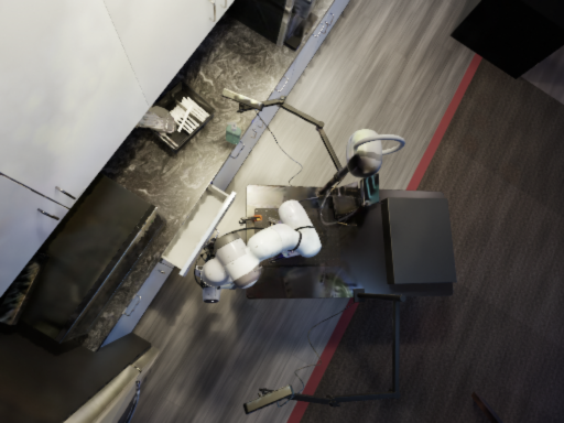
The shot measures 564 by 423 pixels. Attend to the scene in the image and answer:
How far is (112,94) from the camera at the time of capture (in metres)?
1.188

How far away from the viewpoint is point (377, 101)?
3.124 m

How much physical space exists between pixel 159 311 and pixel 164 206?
993 millimetres

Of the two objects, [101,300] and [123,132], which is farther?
[101,300]

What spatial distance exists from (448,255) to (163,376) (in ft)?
6.265

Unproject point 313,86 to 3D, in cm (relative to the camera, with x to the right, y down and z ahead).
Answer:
(25.3, -100.8, 305.2)

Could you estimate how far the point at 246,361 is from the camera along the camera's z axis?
2557 mm

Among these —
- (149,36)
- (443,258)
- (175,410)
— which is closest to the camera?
(149,36)

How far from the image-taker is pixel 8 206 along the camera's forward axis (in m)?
1.037

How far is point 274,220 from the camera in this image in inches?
77.39

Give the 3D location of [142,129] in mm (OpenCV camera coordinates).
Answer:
(-703, -414, 1911)

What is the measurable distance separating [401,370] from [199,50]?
98.25 inches

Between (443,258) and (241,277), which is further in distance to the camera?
(443,258)

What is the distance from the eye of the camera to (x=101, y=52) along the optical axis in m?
1.028

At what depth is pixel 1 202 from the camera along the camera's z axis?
39.46 inches

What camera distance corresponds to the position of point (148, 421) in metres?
2.389

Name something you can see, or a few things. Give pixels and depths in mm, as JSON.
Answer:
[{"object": "black tray", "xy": [167, 104], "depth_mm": 1953}, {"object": "long grey-blue panel", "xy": [144, 293], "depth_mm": 2068}]

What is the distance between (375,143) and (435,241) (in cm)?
91.9
